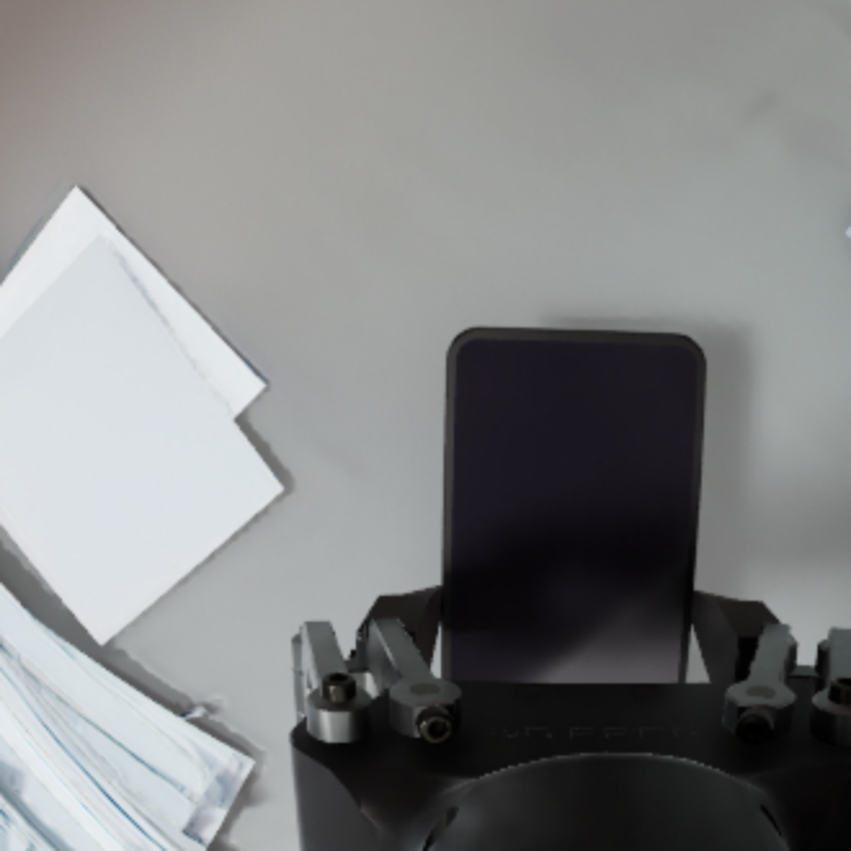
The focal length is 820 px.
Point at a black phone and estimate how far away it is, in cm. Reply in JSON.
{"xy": [540, 413], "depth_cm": 21.6}
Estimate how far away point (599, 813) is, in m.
0.074
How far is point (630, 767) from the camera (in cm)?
8.4
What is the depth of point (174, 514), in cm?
26.4
